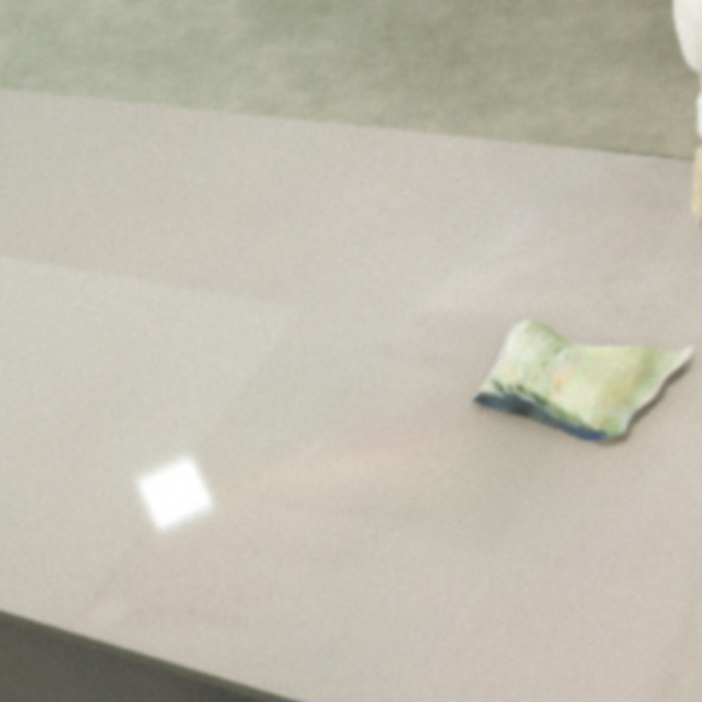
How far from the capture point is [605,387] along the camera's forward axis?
5.667ft

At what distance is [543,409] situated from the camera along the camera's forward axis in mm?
1734

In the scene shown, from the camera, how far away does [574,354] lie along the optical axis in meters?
1.771

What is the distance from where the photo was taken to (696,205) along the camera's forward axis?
1.866 metres

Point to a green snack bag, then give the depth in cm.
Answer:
(572, 378), 174.2 cm

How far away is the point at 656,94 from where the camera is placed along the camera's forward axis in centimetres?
365.7

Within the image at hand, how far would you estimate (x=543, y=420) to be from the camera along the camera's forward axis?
5.719 feet

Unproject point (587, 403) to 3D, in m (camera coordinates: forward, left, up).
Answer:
(1.718, -0.259, -0.057)

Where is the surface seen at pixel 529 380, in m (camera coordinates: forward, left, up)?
(1.753, -0.199, -0.034)

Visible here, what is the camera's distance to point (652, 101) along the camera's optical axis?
3.642 meters

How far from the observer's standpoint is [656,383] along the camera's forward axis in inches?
68.43
